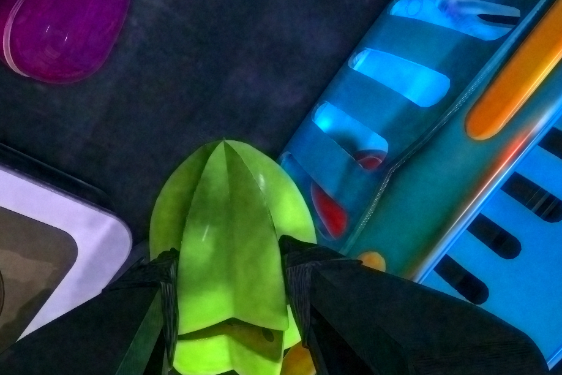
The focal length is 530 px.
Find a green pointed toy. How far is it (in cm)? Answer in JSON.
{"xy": [207, 198], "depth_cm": 13.0}
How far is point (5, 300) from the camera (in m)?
0.218
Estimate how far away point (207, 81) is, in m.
0.244
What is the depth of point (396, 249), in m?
0.174
